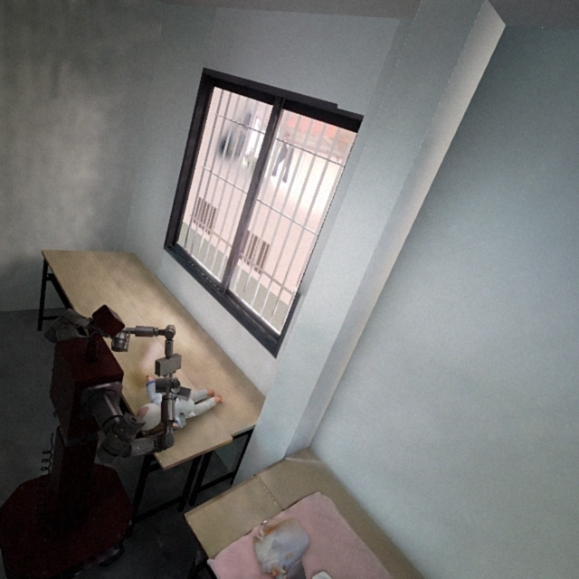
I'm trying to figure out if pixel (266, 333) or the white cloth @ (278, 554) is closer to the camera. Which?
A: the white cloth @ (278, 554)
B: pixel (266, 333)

A

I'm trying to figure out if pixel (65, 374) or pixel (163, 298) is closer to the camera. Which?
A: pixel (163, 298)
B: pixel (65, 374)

B

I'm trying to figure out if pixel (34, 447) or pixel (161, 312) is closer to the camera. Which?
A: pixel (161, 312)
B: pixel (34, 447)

B

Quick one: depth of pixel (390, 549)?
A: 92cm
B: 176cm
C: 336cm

B

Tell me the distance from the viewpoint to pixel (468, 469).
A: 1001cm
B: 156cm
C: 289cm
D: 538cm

B

